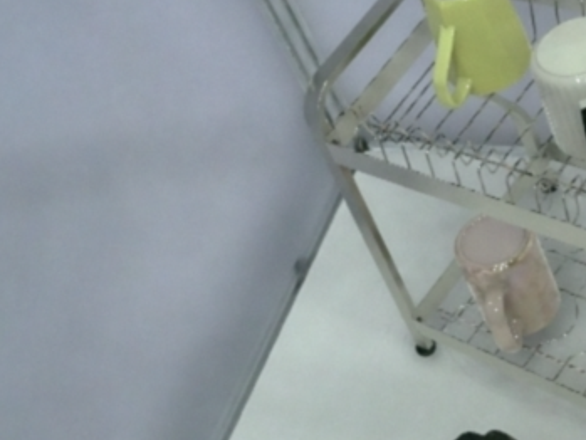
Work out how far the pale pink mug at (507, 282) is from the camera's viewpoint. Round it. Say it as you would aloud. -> five feet
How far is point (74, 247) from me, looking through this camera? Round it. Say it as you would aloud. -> five feet
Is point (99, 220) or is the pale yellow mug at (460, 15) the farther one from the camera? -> point (99, 220)
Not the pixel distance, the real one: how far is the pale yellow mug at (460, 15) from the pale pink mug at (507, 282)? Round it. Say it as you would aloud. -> one foot
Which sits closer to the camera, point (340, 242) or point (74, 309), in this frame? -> point (74, 309)
